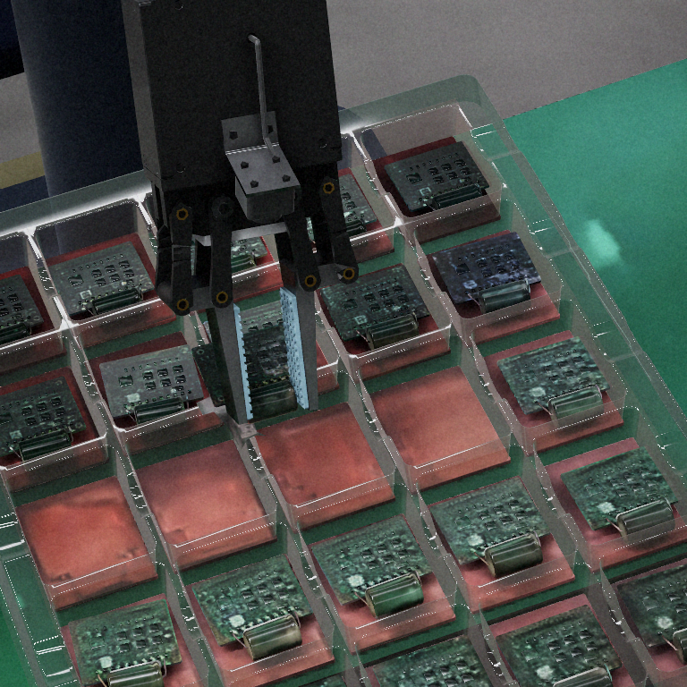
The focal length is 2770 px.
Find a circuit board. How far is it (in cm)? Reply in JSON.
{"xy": [436, 186], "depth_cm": 162.5}
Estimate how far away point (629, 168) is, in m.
1.64
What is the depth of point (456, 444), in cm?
150.0
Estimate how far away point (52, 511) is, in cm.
148.5
